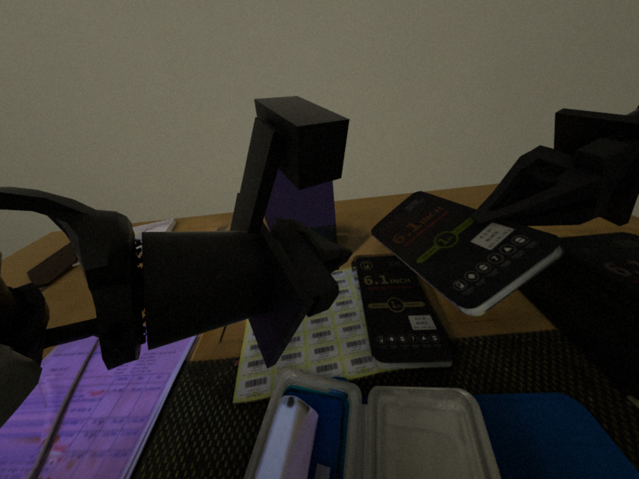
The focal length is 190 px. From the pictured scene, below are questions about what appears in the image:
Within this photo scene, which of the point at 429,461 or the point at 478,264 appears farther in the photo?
the point at 478,264

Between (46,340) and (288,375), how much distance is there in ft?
0.607

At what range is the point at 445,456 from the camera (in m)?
0.133

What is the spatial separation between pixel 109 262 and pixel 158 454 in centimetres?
25.1

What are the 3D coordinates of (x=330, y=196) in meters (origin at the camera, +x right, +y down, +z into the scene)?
(0.014, -0.056, 0.254)

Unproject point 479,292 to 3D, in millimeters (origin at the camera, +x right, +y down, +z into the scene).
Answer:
(138, 46, 166)

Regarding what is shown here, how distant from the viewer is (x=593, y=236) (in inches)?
9.05

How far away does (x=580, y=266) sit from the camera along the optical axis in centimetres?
20.8

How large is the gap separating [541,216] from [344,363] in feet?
0.826

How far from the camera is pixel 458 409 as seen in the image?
0.468 feet

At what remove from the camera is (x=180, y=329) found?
86mm

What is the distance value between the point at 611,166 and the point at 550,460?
23.7 centimetres

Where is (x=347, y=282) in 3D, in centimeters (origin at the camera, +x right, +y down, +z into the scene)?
(4.6, 7.2, 32.0)

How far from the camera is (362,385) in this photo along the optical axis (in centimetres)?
21.2

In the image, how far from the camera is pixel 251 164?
87 millimetres

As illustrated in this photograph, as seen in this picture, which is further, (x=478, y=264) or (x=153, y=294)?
(x=478, y=264)

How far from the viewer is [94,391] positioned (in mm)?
232

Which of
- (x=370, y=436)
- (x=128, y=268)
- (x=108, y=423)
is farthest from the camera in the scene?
(x=108, y=423)

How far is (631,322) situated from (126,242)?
0.384 metres

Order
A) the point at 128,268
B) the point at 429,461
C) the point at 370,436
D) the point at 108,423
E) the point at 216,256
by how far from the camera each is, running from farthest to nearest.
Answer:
the point at 108,423
the point at 370,436
the point at 429,461
the point at 216,256
the point at 128,268

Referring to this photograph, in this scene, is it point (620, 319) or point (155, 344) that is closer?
point (155, 344)

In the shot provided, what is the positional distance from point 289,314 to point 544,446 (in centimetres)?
25.7

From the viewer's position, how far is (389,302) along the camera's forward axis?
27.1cm
